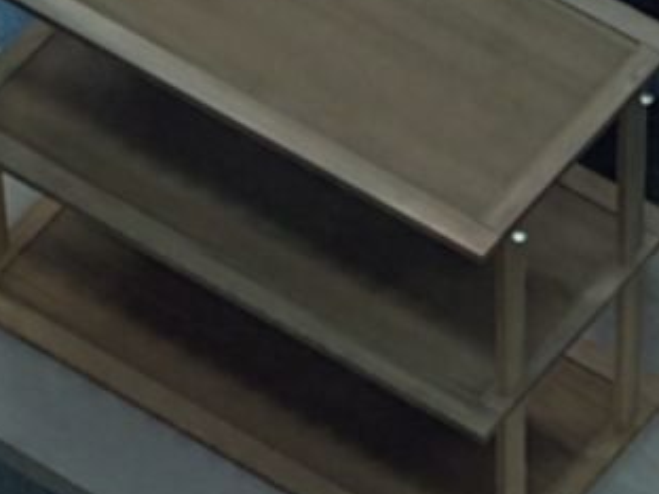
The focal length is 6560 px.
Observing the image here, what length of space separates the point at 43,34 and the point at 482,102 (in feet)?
1.35

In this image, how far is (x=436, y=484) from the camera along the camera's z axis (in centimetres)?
448.7

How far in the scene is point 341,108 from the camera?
4.22 meters

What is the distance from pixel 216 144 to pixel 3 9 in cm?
32.3

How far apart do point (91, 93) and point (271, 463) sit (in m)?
0.28

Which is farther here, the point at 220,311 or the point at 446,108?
the point at 220,311

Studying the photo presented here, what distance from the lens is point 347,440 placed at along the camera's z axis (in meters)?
4.51

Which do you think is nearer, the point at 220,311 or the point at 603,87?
the point at 603,87

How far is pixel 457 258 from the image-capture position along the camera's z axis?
4380 millimetres

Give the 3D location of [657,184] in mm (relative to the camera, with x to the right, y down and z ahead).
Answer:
(226, -43, 4515)

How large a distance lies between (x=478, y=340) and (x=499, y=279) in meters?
0.13

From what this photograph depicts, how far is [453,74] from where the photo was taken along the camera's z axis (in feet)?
13.91

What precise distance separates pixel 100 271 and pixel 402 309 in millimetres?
332

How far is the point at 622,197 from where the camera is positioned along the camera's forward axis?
14.159 ft

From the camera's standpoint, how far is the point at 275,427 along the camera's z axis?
4.52m

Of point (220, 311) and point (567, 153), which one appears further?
point (220, 311)

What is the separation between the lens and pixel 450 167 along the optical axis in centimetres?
418.9

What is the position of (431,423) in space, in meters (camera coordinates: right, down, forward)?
(0.071, 0.122, 4.521)

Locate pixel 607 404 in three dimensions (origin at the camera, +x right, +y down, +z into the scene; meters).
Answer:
(0.192, 0.109, 4.530)

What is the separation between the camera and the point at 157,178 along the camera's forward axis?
442.7 centimetres

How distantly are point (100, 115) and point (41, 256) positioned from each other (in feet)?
0.62
